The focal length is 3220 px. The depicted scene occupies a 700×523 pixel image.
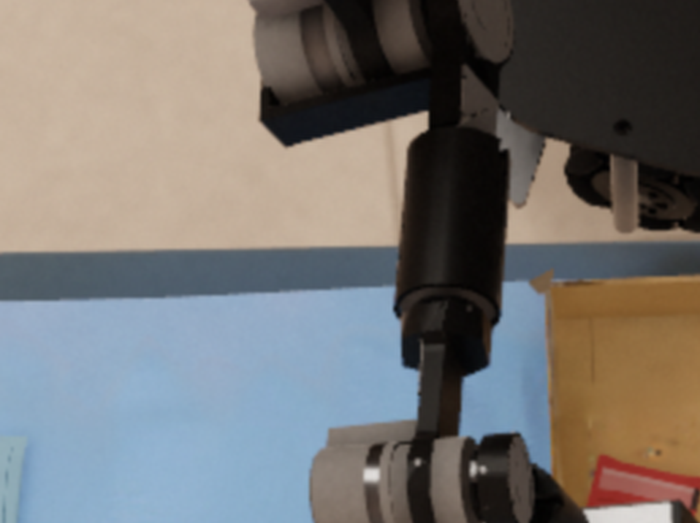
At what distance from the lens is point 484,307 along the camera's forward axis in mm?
1859

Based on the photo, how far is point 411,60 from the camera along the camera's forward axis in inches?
77.15

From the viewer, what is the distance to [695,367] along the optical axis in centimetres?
223.5

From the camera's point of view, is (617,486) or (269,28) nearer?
(269,28)

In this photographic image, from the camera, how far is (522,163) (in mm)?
2553

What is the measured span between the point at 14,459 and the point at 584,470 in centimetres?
40.2

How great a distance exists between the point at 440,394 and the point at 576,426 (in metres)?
0.433

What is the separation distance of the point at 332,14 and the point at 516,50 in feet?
1.408

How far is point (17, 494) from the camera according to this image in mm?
2268

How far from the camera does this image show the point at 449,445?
1784 mm

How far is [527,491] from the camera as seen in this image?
1.800 meters

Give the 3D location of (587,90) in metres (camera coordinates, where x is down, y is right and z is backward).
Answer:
(-0.126, 0.174, -2.366)

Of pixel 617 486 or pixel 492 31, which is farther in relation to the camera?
pixel 617 486

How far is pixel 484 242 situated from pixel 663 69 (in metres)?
0.548

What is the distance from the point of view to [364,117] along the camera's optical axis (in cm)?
198.3

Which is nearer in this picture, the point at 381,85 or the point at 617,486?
the point at 381,85

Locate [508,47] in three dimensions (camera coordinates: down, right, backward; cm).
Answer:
(-13.2, 9.8, -198.6)

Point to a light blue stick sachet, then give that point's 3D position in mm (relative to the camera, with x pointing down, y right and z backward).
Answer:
(9,491), at (162, -239, -2268)
